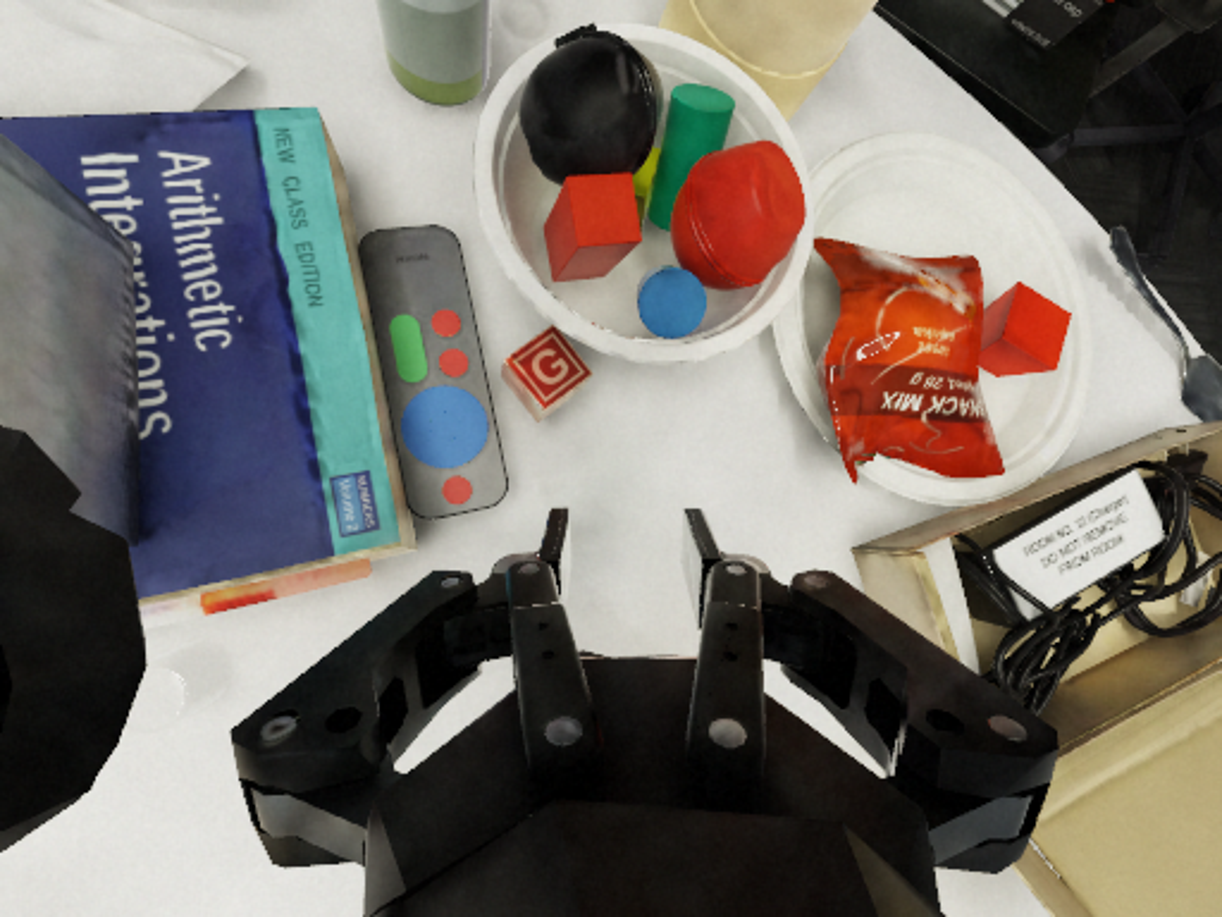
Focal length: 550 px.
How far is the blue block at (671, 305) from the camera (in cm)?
22.6
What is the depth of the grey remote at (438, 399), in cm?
26.3
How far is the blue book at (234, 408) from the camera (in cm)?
21.2
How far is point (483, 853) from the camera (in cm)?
5.6
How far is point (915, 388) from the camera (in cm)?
28.5
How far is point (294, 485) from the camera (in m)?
0.208
